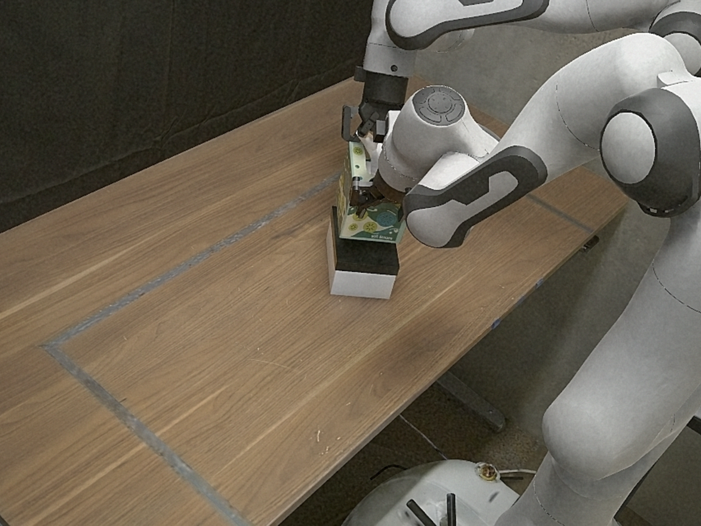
[INFO] point column 517, row 161 distance from lens (metres): 0.97
[INFO] point column 17, row 88 or point column 235, row 244 in front: point column 17, row 88
[INFO] point column 447, row 147 z-depth (metres): 1.15
[INFO] distance between point column 377, row 215 and point column 235, row 244 (metres): 0.30
[INFO] nearer of point column 555, row 1 and point column 476, row 208: point column 476, row 208
